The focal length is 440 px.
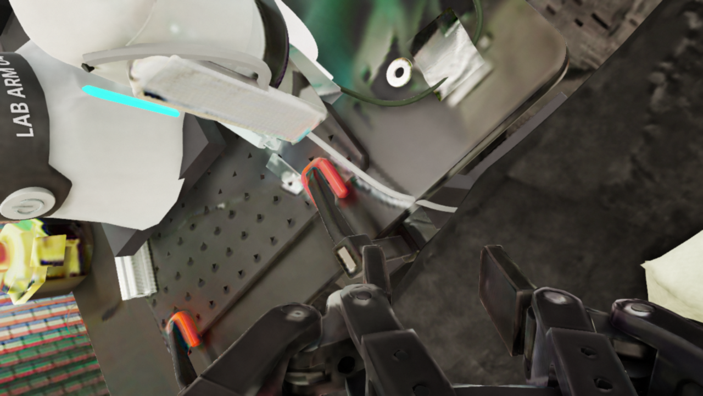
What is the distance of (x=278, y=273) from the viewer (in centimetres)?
40.5

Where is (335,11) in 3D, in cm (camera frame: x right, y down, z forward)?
(-1.3, -15.7, 37.6)

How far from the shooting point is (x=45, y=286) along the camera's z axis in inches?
21.66

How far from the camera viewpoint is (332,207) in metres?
0.330

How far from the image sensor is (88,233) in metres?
0.570

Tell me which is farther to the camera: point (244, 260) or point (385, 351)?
point (244, 260)

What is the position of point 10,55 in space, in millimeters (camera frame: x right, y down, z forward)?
(-248, -103, 323)

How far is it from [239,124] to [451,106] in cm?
15.2

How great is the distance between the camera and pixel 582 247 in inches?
9.92

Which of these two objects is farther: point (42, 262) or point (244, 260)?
point (42, 262)

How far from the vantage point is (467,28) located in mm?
314

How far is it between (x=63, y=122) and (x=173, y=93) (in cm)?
16.2

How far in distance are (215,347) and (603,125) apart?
392 millimetres

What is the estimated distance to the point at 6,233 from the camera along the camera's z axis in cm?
52.7

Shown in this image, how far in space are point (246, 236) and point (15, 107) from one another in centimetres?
19.5

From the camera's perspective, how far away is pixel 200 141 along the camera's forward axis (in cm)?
37.7

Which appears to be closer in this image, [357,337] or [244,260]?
[357,337]

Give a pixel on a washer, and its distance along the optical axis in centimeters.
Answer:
(397, 81), 34.0 centimeters
